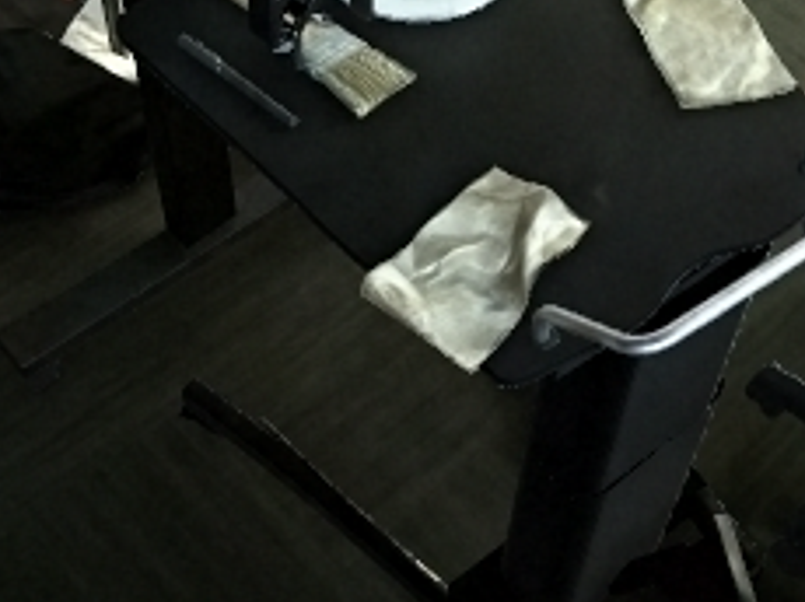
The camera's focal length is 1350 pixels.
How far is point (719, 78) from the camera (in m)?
1.184
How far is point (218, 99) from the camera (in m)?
1.123
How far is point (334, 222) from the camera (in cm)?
105.4
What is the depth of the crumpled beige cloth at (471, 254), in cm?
108.6
